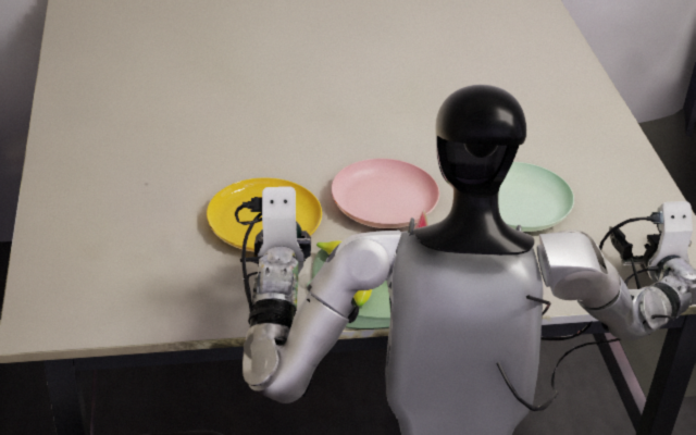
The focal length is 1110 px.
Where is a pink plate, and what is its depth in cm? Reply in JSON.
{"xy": [398, 181], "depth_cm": 202.5}
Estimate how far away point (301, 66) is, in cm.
233.6
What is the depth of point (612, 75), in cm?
297.1
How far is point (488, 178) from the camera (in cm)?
148.4
